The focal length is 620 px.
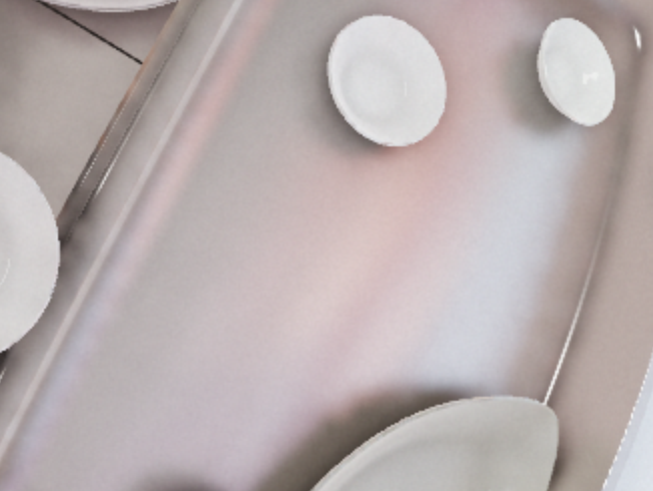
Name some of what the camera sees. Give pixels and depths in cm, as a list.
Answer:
- small white bowl (577, 77): 40.4 cm

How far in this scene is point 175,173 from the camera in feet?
0.969

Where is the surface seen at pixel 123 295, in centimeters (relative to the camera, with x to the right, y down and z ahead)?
(-9.5, 2.5, 28.4)

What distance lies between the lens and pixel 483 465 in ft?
1.177

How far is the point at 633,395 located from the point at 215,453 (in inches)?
9.26

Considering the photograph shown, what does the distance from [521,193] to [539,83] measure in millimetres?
77

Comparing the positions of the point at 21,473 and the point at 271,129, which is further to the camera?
the point at 271,129

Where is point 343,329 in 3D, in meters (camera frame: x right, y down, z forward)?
(0.010, 0.044, 0.329)

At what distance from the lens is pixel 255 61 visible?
1.031 ft

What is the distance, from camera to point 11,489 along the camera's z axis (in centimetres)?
25.8

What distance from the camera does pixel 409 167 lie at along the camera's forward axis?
348mm

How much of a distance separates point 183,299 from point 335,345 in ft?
0.277

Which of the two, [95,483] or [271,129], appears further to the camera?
[271,129]

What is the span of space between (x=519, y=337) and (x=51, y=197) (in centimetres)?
32.0

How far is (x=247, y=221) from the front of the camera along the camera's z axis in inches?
12.19

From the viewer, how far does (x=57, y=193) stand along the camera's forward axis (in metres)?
0.394

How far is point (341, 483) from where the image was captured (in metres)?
0.317
